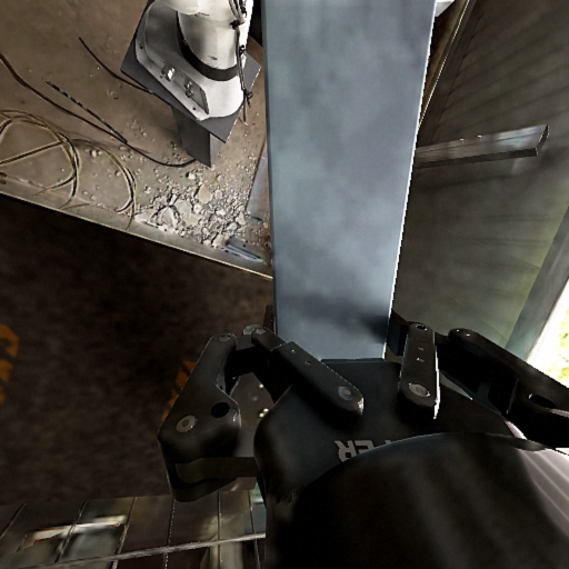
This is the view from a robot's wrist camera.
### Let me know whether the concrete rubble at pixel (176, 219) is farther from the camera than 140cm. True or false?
False

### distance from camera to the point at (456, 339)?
11.0cm

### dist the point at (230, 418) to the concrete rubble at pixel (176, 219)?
110.8cm

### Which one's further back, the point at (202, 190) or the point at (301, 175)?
The point at (202, 190)

